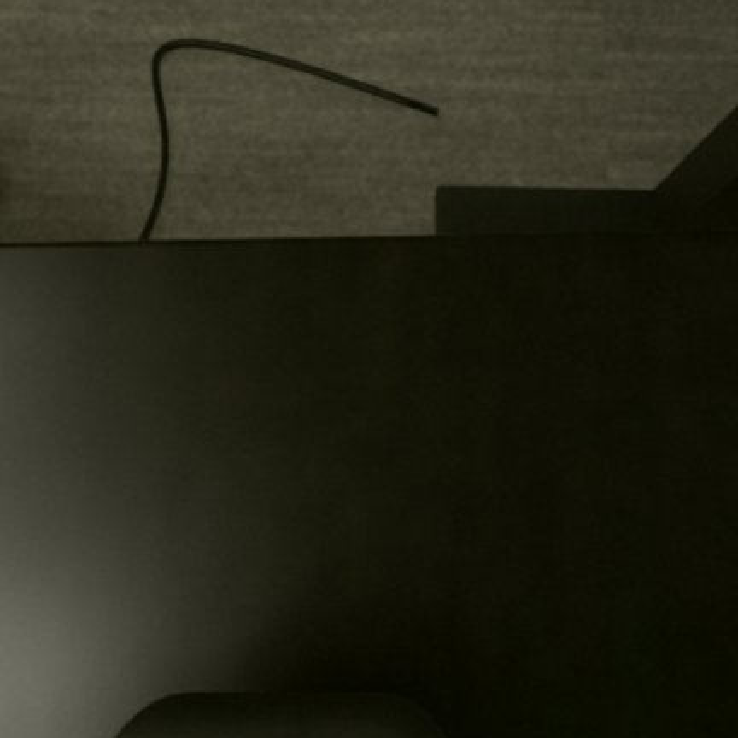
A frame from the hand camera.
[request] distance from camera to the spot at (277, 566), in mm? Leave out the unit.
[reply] 162
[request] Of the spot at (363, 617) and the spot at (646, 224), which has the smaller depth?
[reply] spot at (363, 617)
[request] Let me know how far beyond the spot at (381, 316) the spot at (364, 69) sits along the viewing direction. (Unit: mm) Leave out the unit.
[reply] 824
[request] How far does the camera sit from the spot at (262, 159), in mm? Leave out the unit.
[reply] 967
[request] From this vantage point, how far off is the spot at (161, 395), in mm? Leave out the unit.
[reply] 167
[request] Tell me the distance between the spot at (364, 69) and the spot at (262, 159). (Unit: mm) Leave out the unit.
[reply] 166
